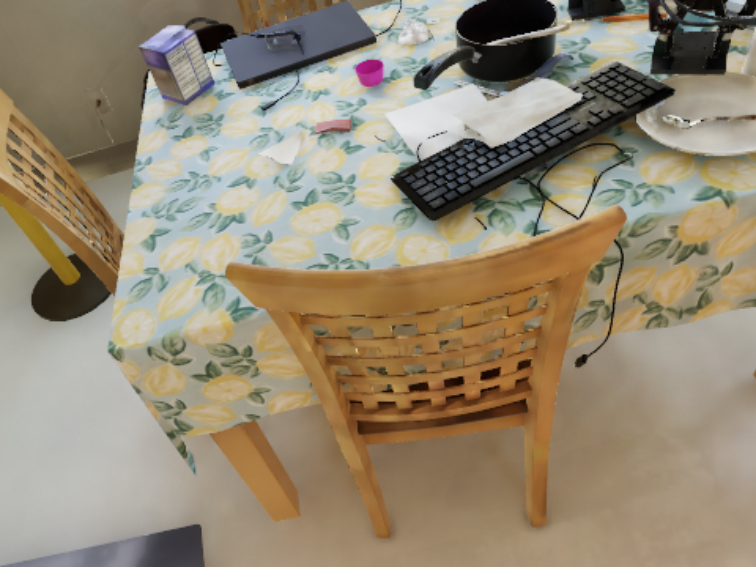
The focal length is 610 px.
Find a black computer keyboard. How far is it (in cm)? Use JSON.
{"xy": [509, 161], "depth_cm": 95.1}
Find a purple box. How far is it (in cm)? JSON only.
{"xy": [178, 59], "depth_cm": 130.6}
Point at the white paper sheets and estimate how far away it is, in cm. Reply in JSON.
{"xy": [526, 104], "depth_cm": 102.1}
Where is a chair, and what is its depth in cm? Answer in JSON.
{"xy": [526, 265], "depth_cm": 63.1}
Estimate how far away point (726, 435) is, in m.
1.372
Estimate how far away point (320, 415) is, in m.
1.637
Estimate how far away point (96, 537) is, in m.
1.544
